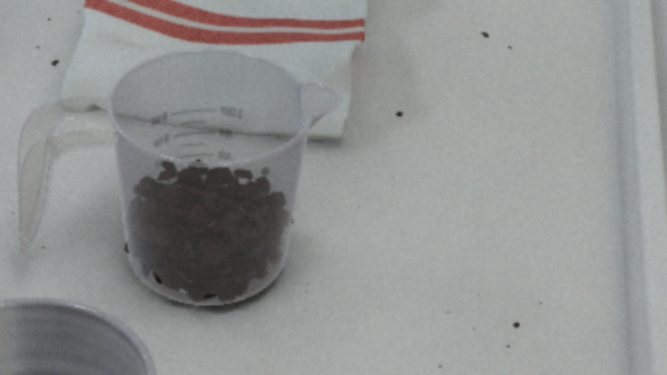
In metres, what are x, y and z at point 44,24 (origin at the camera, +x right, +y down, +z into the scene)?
(-0.155, -0.087, 0.807)

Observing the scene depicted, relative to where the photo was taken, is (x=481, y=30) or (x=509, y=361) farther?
(x=481, y=30)

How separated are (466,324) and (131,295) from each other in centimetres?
14.3

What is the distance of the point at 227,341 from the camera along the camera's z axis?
2.050ft

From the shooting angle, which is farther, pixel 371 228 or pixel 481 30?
pixel 481 30

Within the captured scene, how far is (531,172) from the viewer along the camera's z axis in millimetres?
732

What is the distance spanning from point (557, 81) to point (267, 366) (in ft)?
0.875

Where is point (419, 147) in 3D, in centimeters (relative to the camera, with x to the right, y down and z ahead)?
(4.2, -1.9, 74.1)

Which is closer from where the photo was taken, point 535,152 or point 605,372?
point 605,372

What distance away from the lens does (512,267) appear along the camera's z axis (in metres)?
0.675

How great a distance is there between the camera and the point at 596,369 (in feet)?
2.056

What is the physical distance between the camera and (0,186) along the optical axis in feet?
2.280

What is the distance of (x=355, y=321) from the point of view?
64.0cm

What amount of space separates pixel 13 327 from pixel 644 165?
12.82 inches

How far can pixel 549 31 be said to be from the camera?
0.837 metres

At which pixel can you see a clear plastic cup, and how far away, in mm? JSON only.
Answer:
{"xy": [262, 112], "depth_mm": 655}

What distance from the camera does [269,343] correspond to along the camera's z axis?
626 mm

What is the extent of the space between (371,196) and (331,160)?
0.032 metres
